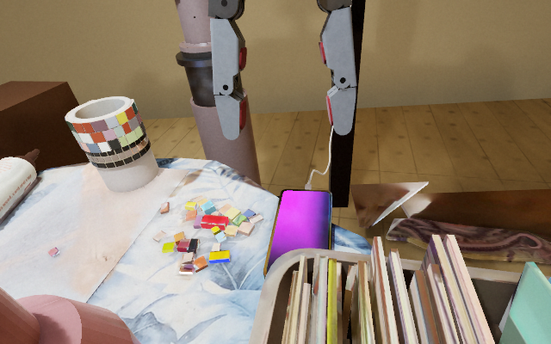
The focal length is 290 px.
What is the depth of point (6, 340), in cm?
8.5
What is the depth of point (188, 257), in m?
0.385
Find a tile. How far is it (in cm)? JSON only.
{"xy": [213, 258], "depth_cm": 38.2}
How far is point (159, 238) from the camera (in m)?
0.421
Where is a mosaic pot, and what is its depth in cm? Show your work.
Position in the image: (121, 155)
Endpoints: (94, 99), (138, 188)
Apparent span = sqrt((138 - 94)^2 + (188 - 99)^2) = 99 px
Real span ≈ 17.0 cm
Distance = focal length * real span / apparent span = 290 * 17.0 / 99 = 49.8 cm
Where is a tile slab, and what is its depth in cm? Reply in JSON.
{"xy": [362, 309], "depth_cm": 21.6}
